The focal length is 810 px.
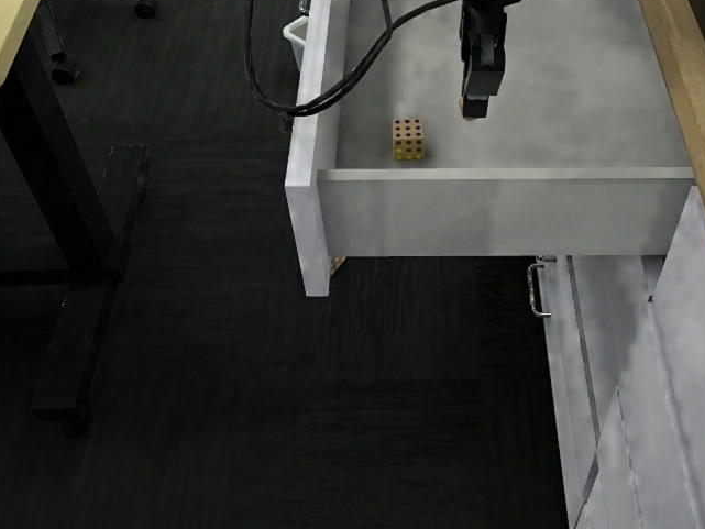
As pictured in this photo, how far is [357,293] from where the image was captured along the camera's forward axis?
1.55 meters

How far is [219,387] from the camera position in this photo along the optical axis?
144.1 centimetres

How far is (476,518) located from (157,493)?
50.3 centimetres

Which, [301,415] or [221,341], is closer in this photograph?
[301,415]

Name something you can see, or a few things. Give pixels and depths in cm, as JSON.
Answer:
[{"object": "counter drawer", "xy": [631, 525], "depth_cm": 74.0}, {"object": "office chair", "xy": [59, 75], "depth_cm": 198.0}, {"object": "small cube", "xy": [403, 139], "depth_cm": 75.1}]

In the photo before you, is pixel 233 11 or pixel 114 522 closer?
pixel 114 522

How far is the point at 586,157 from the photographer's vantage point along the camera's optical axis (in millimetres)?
761

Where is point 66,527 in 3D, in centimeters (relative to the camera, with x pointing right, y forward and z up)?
(-43.6, 130.7, -40.2)

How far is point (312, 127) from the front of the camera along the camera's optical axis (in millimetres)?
645

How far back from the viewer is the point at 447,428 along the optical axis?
1357 millimetres

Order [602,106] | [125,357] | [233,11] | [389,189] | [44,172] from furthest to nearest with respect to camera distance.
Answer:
[233,11], [125,357], [44,172], [602,106], [389,189]

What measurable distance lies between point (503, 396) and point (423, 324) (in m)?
0.20

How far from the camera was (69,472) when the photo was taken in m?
1.36

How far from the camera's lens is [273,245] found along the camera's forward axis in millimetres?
1635

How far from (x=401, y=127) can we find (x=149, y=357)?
88.6cm

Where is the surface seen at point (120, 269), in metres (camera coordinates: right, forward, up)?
(-0.404, 1.463, -0.008)

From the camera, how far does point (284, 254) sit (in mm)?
1619

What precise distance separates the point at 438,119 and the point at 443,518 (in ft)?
2.32
